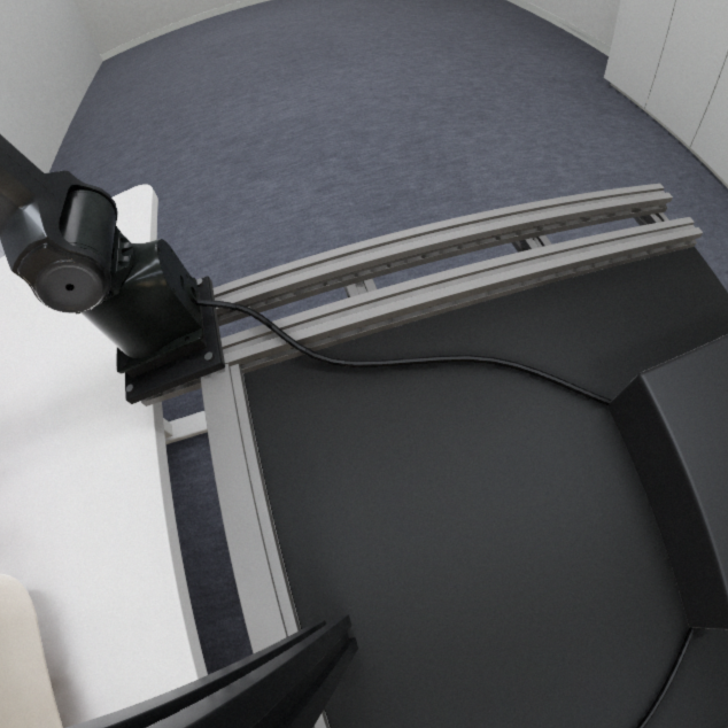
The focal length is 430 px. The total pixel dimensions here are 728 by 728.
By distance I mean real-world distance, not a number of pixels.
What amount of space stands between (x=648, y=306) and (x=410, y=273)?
107.2 centimetres

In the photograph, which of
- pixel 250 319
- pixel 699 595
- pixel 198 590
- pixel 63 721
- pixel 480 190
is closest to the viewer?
pixel 699 595

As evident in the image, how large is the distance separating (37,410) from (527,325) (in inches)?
23.78

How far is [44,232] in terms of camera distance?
0.214 metres

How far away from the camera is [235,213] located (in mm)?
1683

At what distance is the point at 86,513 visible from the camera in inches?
15.10

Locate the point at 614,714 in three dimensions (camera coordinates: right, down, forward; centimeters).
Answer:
(21.9, 28.7, 23.1)

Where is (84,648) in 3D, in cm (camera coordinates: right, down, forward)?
(-29.0, 29.6, 31.1)

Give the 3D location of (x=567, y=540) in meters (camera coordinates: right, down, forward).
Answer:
(0.173, 0.144, 0.311)

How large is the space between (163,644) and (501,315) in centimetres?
46.7

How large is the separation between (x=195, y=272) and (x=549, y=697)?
164.0 cm

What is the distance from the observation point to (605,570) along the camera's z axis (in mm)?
295

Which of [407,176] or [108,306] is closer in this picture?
[108,306]

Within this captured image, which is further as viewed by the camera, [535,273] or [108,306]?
[535,273]

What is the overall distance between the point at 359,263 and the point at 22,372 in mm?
503

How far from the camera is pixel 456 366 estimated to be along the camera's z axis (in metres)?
0.394

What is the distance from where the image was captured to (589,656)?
0.262 metres

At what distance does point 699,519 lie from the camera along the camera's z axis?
9.67 inches

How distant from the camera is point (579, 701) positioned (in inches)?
9.59

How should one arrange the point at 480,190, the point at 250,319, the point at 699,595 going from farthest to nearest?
1. the point at 480,190
2. the point at 250,319
3. the point at 699,595

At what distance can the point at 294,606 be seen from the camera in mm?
296

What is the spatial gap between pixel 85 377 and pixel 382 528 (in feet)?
1.352
